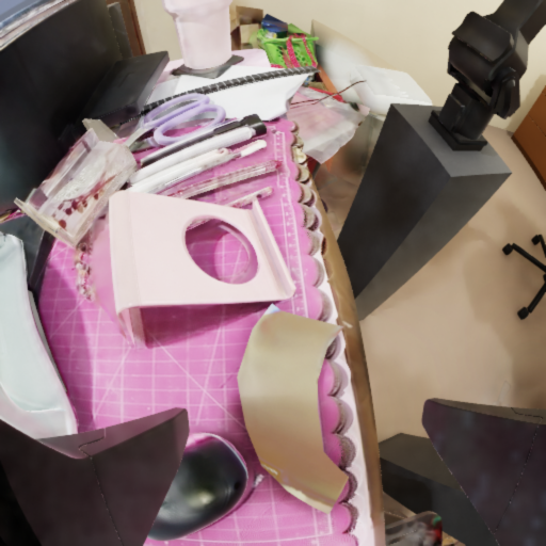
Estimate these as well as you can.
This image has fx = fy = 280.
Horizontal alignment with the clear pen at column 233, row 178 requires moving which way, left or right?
left
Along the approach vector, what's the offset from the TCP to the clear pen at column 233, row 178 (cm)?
Looks like 13.4 centimeters.
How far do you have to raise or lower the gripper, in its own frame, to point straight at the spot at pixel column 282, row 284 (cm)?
Move 5.0 centimeters up.
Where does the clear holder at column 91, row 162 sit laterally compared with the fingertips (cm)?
From here, 17.5 centimeters left.
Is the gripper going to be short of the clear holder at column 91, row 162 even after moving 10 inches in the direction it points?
no
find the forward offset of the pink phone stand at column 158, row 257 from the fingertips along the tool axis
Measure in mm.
It's 56 millimeters.
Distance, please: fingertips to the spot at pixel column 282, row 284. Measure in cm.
Roughly 11.6 centimeters.
